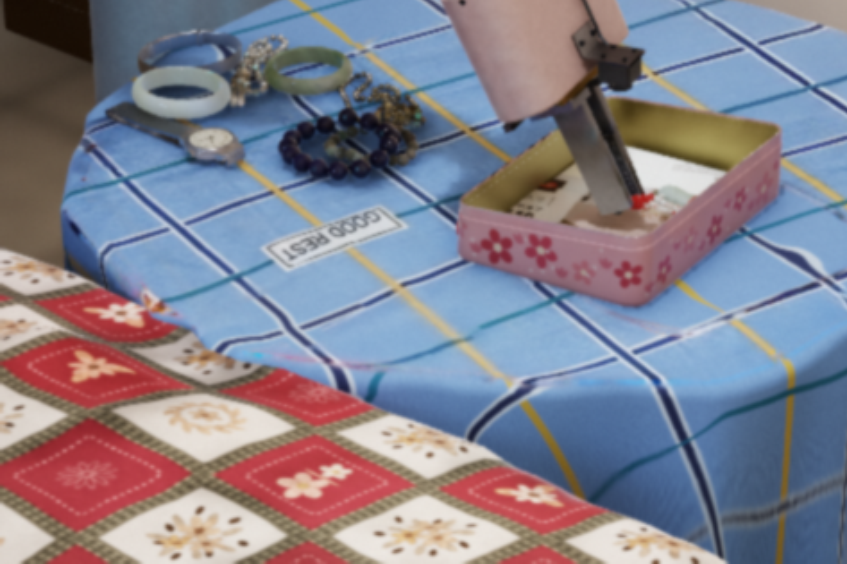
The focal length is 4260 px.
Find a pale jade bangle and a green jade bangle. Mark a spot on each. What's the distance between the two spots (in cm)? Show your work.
Pale jade bangle: pixel (219, 97), depth ≈ 311.6 cm
Green jade bangle: pixel (305, 56), depth ≈ 319.4 cm
Gap across the image ≈ 6.7 cm
Depth gap = 319.4 - 311.6 = 7.8 cm
Straight-line distance = √(gap across the image² + depth gap²) = √(6.7² + 7.8²) = 10.3 cm
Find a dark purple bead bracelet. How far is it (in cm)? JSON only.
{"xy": [287, 145], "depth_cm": 305.1}
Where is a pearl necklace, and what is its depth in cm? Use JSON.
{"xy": [262, 52], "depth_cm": 320.3}
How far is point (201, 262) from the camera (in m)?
2.924
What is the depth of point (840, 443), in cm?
287.7
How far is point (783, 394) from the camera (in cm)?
280.7
